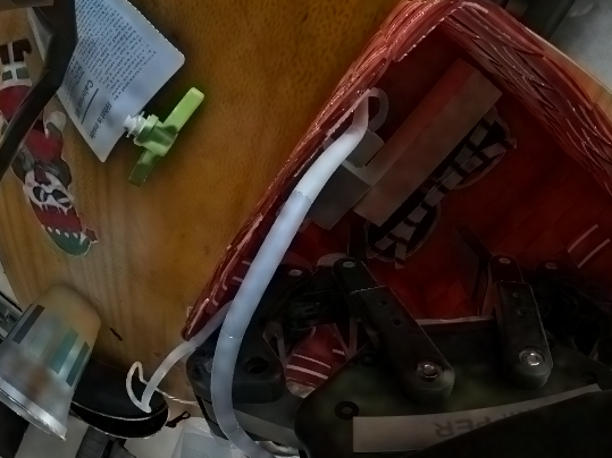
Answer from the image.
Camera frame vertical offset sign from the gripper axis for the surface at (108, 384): down
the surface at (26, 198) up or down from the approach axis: up
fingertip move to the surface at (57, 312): left: 27.3 centimeters, down: 8.6 centimeters, forward: 1.3 centimeters
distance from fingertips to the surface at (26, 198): 27.7 centimeters
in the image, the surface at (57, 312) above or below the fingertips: below
